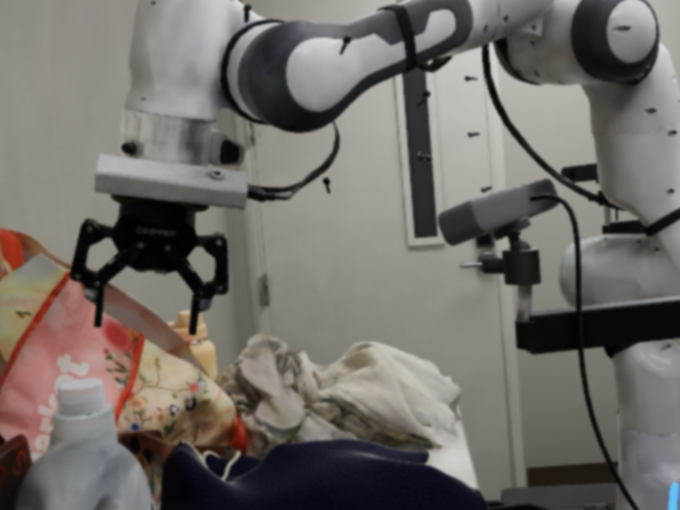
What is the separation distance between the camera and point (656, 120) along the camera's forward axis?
111.2 cm

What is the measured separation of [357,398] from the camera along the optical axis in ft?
5.162

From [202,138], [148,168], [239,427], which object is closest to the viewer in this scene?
[148,168]

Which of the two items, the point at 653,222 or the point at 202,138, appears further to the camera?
the point at 653,222

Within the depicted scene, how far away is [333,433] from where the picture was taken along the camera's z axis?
1.516 meters

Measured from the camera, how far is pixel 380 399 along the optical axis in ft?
5.145

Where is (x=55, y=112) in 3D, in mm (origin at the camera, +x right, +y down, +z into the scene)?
(-576, -288, 1929)

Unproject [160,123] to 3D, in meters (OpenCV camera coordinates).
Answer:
(-0.165, -0.121, 0.877)

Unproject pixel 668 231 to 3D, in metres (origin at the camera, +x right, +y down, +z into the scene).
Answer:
(0.393, -0.028, 1.129)

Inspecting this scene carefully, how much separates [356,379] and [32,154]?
2.461 feet

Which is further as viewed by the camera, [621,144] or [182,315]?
[182,315]

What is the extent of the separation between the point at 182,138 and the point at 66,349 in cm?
55.2

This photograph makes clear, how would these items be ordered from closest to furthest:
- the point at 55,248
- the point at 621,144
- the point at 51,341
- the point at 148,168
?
the point at 148,168 → the point at 621,144 → the point at 51,341 → the point at 55,248

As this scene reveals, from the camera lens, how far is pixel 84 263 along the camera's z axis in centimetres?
92.0

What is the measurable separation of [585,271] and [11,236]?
0.854 metres

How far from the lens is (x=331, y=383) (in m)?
1.621

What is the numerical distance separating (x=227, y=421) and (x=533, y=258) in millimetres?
805

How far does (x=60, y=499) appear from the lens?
33.45 inches

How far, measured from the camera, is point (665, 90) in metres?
1.112

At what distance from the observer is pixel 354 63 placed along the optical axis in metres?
0.867

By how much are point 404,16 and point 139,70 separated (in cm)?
25.2

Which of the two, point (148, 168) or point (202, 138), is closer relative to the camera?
point (148, 168)

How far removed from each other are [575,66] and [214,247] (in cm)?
45.1
